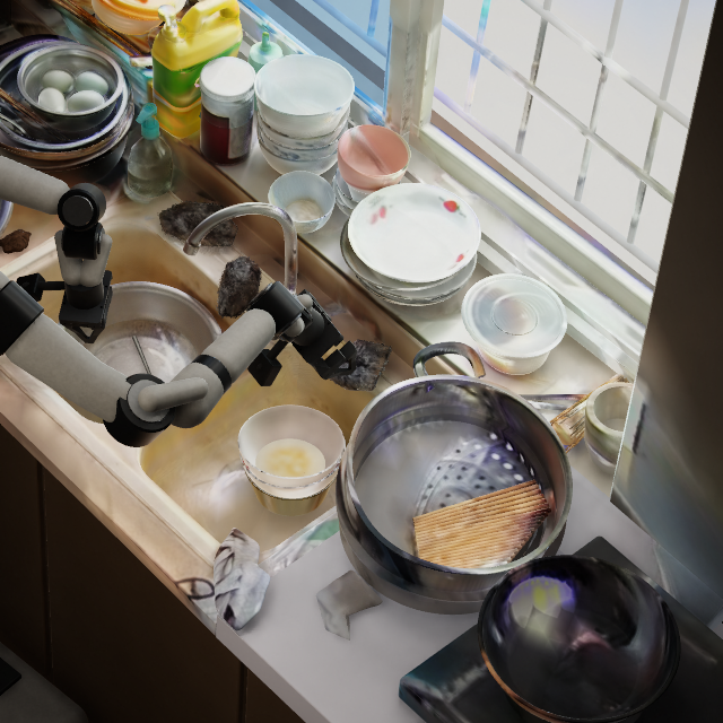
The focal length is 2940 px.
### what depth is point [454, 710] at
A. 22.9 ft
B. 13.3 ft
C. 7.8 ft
B.

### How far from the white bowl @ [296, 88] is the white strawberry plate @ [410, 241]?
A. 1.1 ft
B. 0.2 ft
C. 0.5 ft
A.

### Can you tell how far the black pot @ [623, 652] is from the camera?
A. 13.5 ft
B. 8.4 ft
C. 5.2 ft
A.

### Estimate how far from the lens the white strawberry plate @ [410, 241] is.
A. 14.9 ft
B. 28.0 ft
A.

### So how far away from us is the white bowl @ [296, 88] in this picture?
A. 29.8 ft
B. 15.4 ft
B.

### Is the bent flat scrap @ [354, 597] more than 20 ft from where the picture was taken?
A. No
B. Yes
A.

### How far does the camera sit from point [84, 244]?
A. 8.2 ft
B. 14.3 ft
B.

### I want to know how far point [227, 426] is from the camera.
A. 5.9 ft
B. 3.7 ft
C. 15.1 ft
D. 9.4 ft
C.

